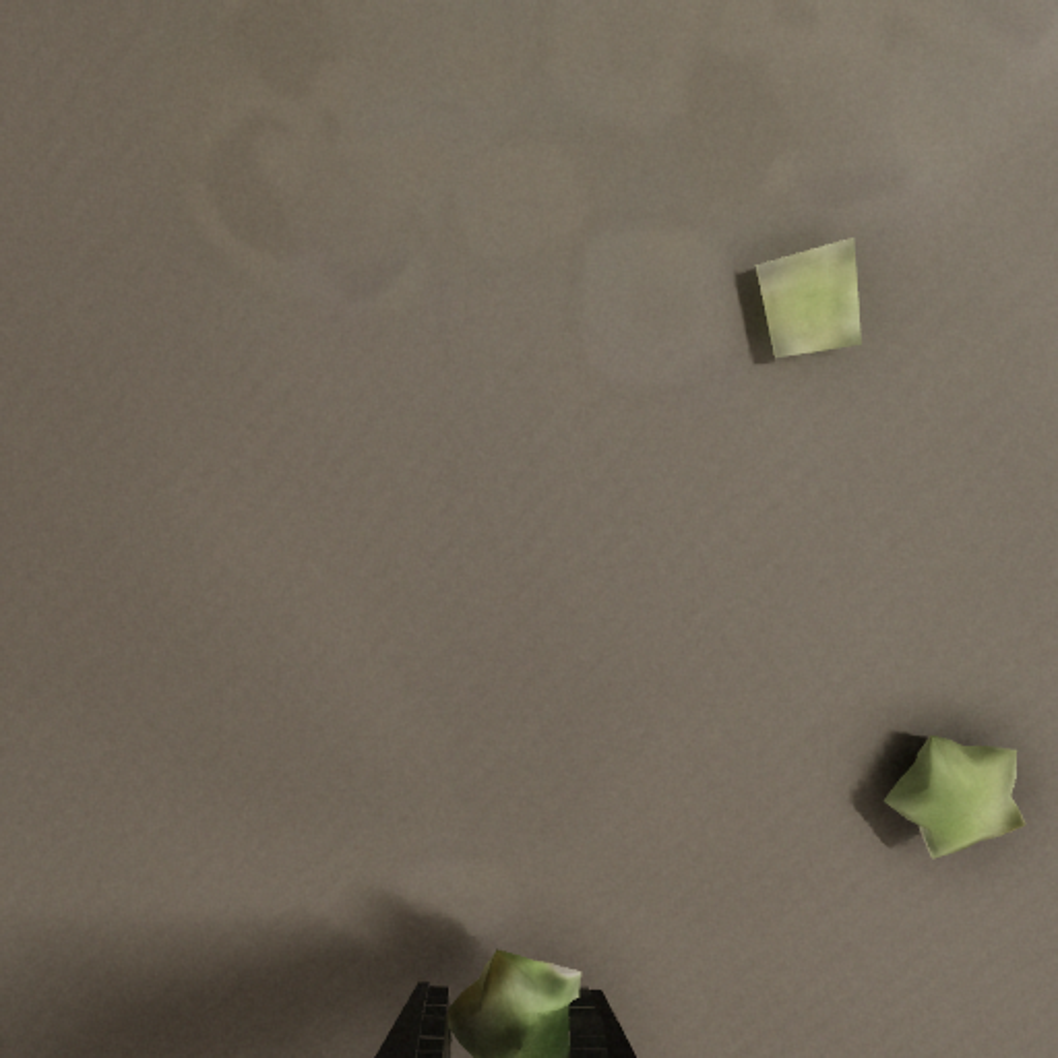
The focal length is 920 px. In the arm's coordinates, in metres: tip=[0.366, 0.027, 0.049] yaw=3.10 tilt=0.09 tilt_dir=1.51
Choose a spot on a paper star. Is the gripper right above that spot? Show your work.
Paper star: at (974, 780)
Where the gripper would land: (514, 897)
Offset right in the image ≈ 0.053 m
Offset up in the image ≈ 0.022 m
Image right, in the arm's axes = (cos(yaw), sin(yaw)) = (cos(3.10), sin(3.10)) = (-0.999, 0.042)
Image up, in the arm's axes = (-sin(yaw), cos(yaw)) = (-0.042, -0.999)
Move = offset right · image right + offset up · image up = 0.053 · (-0.999, 0.042) + 0.022 · (-0.042, -0.999) = (-0.054, -0.020) m
Goal = tip + move = (0.366, 0.027) + (-0.054, -0.020) = (0.312, 0.007) m
Distance to move = √((-0.054)² + (-0.020)²) = 0.058 m
Lined up (within 0.02 m)? 0.058 ≥ 0.02, so no
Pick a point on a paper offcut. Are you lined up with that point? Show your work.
Paper offcut: at (790, 290)
Where the gripper would land: (514, 897)
Offset right in the image ≈ 0.029 m
Offset up in the image ≈ 0.076 m
Image right, in the arm's axes = (cos(yaw), sin(yaw)) = (cos(3.10), sin(3.10)) = (-0.999, 0.042)
Image up, in the arm's axes = (-sin(yaw), cos(yaw)) = (-0.042, -0.999)
Move = offset right · image right + offset up · image up = 0.029 · (-0.999, 0.042) + 0.076 · (-0.042, -0.999) = (-0.032, -0.075) m
Goal = tip + move = (0.366, 0.027) + (-0.032, -0.075) = (0.334, -0.048) m
Distance to move = √((-0.032)² + (-0.075)²) = 0.082 m
Lined up (within 0.02 m)? 0.082 ≥ 0.02, so no
